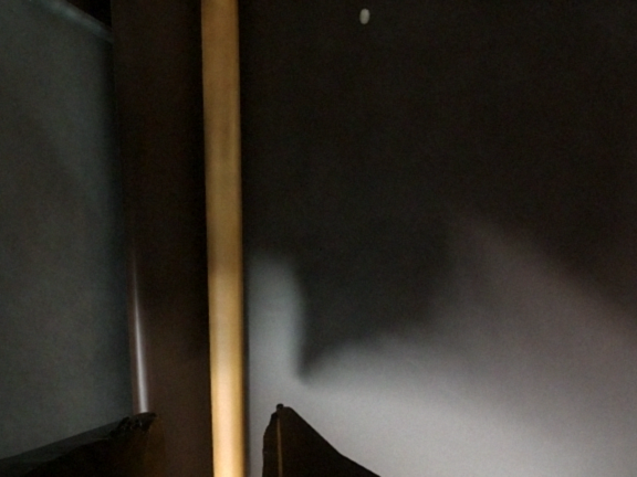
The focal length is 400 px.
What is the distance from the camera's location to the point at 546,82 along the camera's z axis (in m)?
0.073

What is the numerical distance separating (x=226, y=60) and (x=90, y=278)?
0.053m

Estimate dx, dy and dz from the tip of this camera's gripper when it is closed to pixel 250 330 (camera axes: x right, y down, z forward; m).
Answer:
(0.001, -0.017, 0.020)

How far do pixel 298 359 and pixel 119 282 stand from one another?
0.045 meters

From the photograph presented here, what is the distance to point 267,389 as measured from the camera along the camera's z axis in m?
0.094

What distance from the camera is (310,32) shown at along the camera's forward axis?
3.21 inches

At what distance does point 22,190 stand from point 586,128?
0.098 meters

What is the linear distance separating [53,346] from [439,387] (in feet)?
0.252

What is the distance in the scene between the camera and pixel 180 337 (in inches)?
3.51

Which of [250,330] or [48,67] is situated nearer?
[48,67]

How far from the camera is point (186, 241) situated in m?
0.088

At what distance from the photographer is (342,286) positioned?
86 millimetres

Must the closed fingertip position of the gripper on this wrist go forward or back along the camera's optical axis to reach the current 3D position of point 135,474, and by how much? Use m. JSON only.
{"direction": "back", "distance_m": 0.017}

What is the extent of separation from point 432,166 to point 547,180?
0.020 metres

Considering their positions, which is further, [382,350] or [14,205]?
[382,350]

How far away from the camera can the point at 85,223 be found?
7.8 cm

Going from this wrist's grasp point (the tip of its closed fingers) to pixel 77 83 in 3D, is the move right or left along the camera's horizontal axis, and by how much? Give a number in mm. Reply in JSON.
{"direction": "left", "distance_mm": 30}

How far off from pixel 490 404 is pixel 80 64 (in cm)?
10.6

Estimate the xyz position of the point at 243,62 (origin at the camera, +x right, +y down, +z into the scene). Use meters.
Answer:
(-0.016, -0.039, 0.086)

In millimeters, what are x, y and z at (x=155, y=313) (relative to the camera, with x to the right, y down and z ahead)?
(-36, 16, 85)

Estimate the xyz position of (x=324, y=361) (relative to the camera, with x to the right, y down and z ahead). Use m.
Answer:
(0.001, 0.028, 0.089)

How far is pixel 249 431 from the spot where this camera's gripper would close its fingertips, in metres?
0.025

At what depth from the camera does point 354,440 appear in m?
0.090

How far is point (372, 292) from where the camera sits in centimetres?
8.5

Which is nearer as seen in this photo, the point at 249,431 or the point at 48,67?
the point at 48,67
